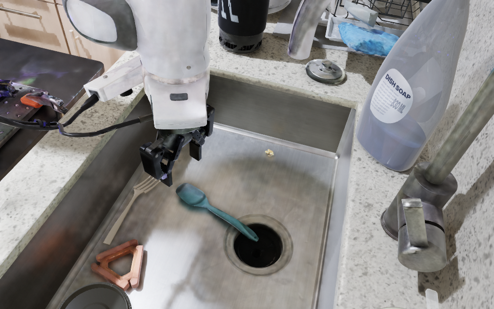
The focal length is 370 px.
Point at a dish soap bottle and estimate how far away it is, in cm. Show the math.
Pixel: (384, 117)
Endpoints: (382, 63), (450, 93)
Apparent span = √((450 − 382)² + (93 − 63)²) = 74 px
Real span ≈ 10.5 cm
Depth = focal length × real span / apparent span = 370 × 10.5 / 74 = 52.5 cm
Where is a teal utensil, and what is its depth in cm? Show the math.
Pixel: (194, 199)
Endpoints: (178, 187), (255, 233)
Apparent span = √((255 − 178)² + (233 − 187)²) = 90 px
Real span ≈ 17.5 cm
Depth = focal length × real span / apparent span = 370 × 17.5 / 90 = 71.9 cm
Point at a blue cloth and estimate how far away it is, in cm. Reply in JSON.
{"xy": [357, 39], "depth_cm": 69.6}
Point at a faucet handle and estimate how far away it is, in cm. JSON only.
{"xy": [413, 253], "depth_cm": 41.5}
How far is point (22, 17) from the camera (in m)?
1.262
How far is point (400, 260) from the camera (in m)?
0.431
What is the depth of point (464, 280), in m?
0.415
